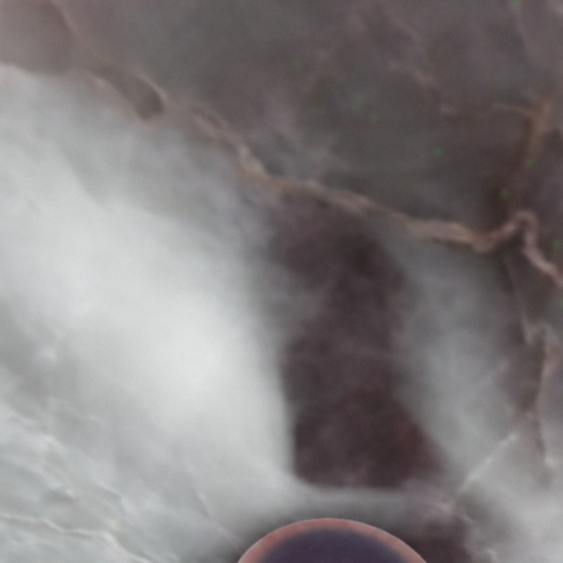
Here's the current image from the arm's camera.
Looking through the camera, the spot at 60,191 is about 0.097 meters away.
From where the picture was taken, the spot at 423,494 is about 0.119 meters away.
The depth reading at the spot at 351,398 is 0.111 meters.
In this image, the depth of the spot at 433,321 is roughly 0.105 meters.
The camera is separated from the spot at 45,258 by 0.101 meters.
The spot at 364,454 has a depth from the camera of 0.115 meters.
